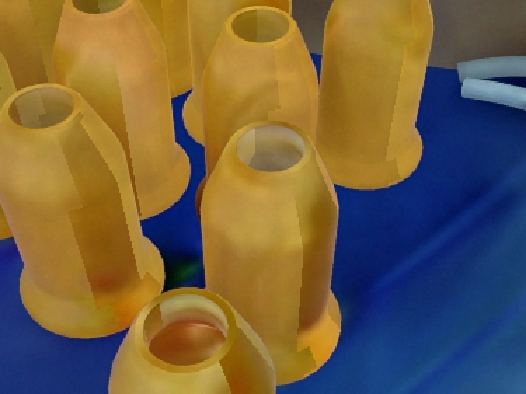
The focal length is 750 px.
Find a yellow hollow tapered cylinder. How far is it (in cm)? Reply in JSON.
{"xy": [363, 70], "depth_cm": 17.7}
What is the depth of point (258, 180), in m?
0.128
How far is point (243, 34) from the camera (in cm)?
16.2
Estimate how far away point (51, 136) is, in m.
0.138
